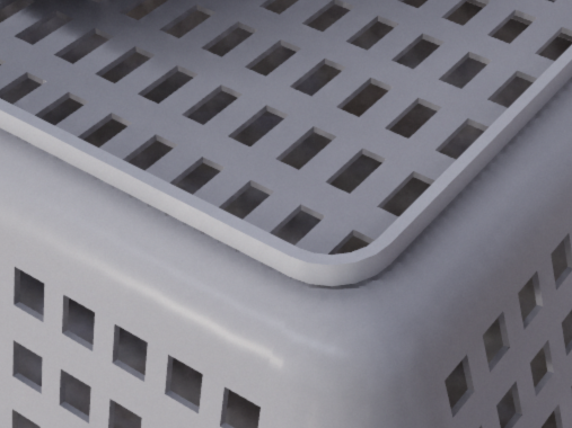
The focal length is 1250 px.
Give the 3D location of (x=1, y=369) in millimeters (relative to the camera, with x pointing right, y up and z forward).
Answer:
(-46, -25, 208)

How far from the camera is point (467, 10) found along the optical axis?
40.3 cm

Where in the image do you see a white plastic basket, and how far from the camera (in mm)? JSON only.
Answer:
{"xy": [361, 349], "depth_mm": 166}

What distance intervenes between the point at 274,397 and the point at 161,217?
32mm

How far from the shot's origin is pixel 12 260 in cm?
19.6

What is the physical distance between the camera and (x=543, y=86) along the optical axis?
0.20m

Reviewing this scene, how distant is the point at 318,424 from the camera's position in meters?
0.17

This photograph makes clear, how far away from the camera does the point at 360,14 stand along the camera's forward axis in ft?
0.72

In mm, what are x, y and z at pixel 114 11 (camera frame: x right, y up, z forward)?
(-30, 36, 224)

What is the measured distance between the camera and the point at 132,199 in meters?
0.19

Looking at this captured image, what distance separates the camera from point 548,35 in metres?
0.21

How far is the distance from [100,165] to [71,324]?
129mm

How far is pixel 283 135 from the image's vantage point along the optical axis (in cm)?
19.6

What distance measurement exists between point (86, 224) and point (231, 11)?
56mm
